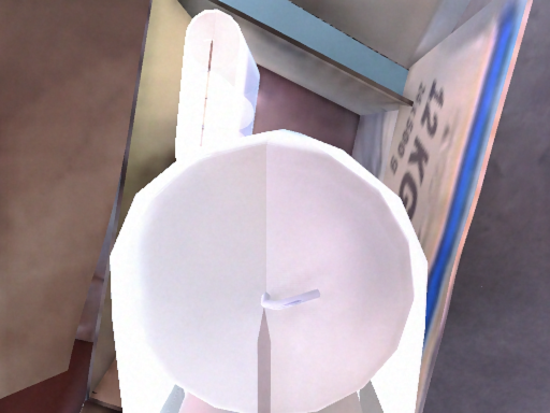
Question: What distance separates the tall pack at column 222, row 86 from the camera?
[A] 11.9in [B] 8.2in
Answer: [A]

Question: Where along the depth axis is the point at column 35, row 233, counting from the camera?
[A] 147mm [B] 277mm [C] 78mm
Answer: [B]

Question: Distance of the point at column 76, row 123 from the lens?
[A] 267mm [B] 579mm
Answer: [A]

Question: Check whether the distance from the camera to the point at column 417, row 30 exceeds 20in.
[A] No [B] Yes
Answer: [A]

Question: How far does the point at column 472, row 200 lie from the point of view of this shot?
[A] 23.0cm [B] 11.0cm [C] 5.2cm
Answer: [A]

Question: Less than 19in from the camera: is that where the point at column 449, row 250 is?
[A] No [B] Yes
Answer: [B]

